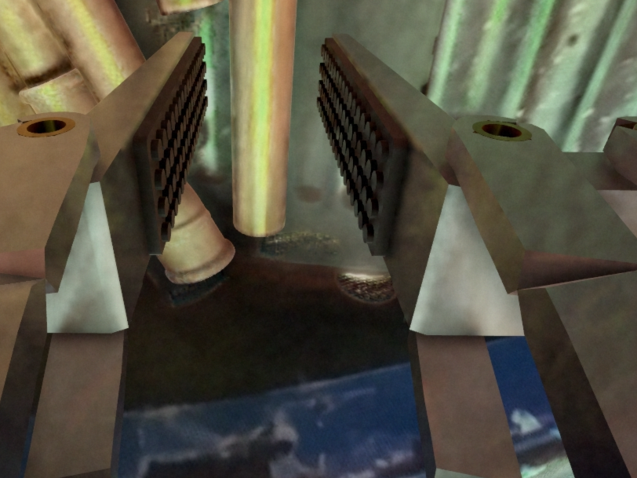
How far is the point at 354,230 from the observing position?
0.611ft

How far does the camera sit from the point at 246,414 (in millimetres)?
150

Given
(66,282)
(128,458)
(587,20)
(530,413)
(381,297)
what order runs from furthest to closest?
(381,297), (530,413), (587,20), (128,458), (66,282)

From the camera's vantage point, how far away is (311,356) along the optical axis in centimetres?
17.3

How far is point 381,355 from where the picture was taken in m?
0.180

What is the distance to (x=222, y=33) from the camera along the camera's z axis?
5.37 inches

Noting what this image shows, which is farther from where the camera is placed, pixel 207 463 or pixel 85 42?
pixel 207 463

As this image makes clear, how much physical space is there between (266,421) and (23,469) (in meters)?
0.071

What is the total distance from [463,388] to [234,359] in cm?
11.9

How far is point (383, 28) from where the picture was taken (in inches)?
5.61

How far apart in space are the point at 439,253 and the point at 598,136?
0.492 ft

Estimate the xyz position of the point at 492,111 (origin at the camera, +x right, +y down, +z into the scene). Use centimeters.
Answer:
(5.9, -4.4, 16.3)

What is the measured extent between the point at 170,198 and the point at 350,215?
0.117 m

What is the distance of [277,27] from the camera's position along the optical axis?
121 mm

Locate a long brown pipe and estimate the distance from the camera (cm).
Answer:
[258, 55], 12.4 cm

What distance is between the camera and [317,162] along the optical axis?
0.549 ft

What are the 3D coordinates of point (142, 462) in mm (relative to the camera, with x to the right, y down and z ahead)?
(-51, 64, 126)

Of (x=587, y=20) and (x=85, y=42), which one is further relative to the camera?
(x=587, y=20)
